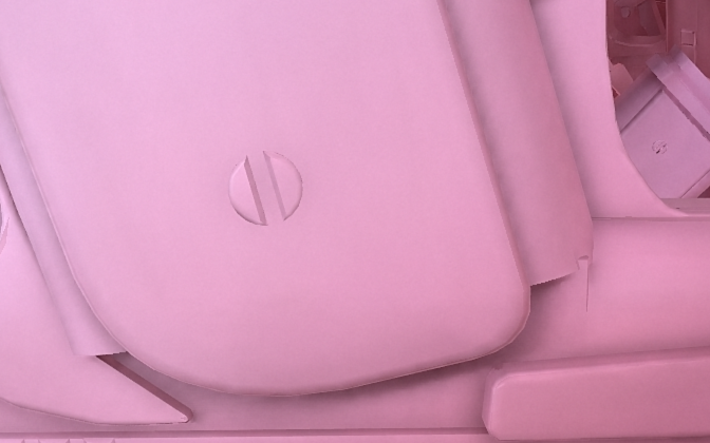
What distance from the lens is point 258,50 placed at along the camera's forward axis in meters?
0.07

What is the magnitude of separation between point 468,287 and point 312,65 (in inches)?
0.67

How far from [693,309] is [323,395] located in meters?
0.03

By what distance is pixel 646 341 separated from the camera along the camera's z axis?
0.278 ft

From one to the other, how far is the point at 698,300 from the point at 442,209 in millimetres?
21

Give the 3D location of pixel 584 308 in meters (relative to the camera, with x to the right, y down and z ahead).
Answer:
(0.016, 0.006, 0.084)

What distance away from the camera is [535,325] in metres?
0.09

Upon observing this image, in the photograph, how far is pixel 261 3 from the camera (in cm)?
7.5

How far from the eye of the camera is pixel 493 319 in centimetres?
7.8

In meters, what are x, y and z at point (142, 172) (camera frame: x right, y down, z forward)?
(-0.013, -0.003, 0.076)

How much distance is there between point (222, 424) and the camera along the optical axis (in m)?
0.09

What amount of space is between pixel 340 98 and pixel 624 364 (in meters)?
0.03

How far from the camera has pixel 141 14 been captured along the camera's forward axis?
75 mm

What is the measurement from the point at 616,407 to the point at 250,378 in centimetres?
2.4

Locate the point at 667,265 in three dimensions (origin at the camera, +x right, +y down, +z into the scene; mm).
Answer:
(22, 3, 86)

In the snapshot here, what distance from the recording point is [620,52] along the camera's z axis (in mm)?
493

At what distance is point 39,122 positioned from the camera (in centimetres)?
7.6
